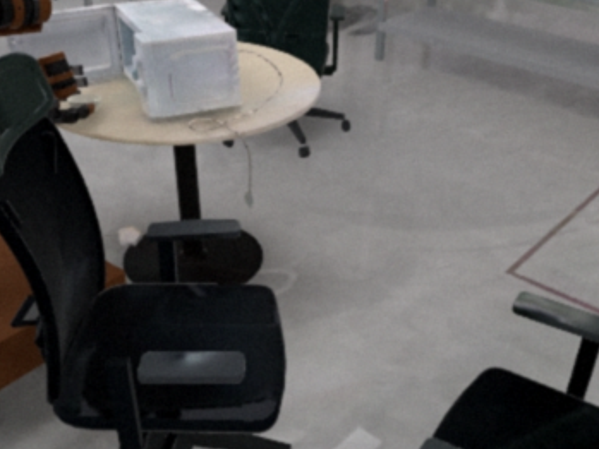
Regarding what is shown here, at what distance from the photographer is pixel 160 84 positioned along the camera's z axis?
2238mm

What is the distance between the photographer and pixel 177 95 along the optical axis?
2.28 meters

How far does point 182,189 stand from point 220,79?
0.59 m

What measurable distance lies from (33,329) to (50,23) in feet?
3.29

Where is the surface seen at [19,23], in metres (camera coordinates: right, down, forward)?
(-0.610, -0.435, 1.620)

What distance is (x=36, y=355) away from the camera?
2.16m

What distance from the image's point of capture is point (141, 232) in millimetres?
3079

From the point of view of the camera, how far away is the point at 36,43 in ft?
7.93

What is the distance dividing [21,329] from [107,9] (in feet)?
3.63

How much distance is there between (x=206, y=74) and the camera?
229.1 centimetres

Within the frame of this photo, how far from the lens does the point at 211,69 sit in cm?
229.1

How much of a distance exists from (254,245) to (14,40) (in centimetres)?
119.1

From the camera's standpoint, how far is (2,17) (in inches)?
62.33

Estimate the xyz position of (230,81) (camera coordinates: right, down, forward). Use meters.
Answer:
(-0.223, -0.454, 2.336)

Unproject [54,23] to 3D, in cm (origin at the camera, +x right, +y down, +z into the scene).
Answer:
(-80.1, -65.2, 241.8)

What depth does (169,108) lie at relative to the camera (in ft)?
7.50
